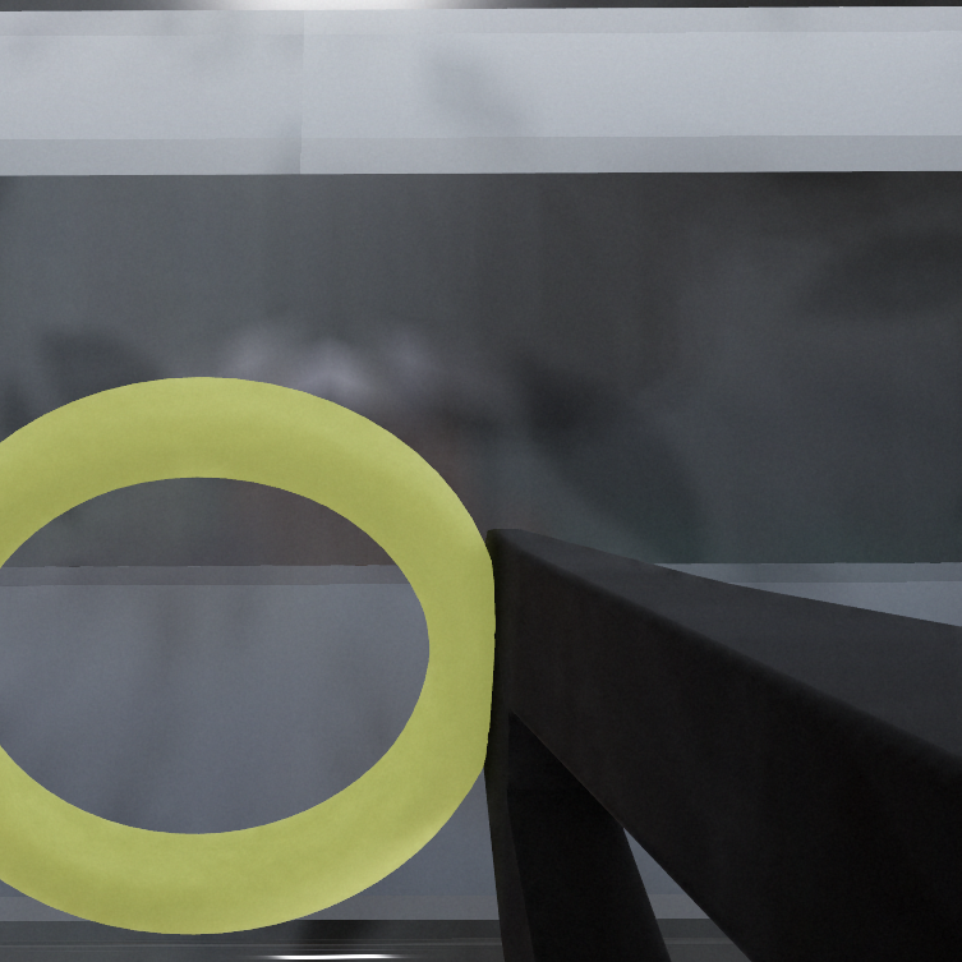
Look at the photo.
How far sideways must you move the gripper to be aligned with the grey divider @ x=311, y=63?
right: 8 mm
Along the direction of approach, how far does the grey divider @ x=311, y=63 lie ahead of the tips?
40 mm
